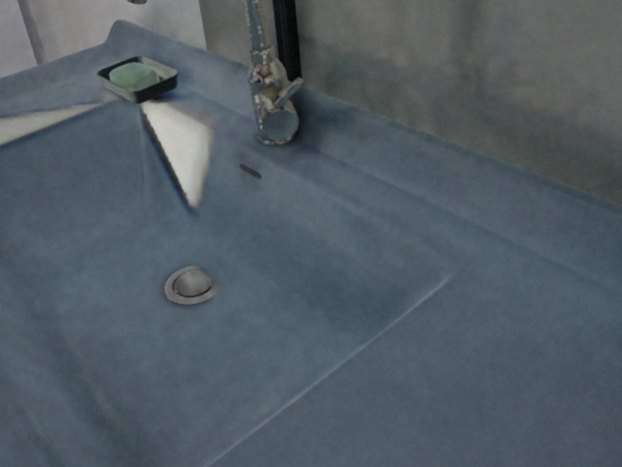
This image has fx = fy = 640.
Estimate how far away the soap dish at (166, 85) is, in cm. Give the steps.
Physical size: about 9.5 cm
Opposite edges: (111, 90), (170, 66)
Apparent size = sqrt((170 - 111)^2 + (90 - 66)^2) = 64 px
Depth = focal length * physical size / apparent size = 640 * 9.5 / 64 = 95.0 cm
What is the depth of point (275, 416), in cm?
44.2
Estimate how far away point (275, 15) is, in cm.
104.0
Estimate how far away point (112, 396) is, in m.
0.617
